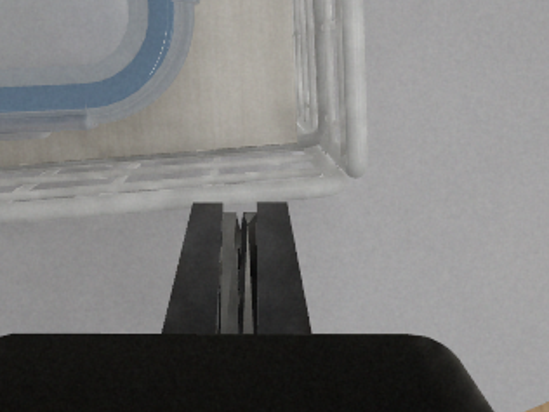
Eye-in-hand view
Operator: Can you estimate how far the surface at column 202, row 306 is from the surface at column 355, row 166 (inches)?
Robot: 3.2 inches.
Operator: Now determine: the surface at column 214, row 46 or the surface at column 61, row 339, which is farther from the camera?
Robot: The surface at column 214, row 46.
Operator: Okay, the surface at column 233, row 25 versus the surface at column 202, row 306: which one's closer to the camera?
Robot: The surface at column 202, row 306.
Operator: What's the distance to the surface at column 127, row 162 from the camera position (inches)?
Robot: 9.1 inches.
Operator: Please identify which of the surface at column 355, row 166 and the surface at column 46, row 150 is nearest the camera.
Robot: The surface at column 355, row 166.
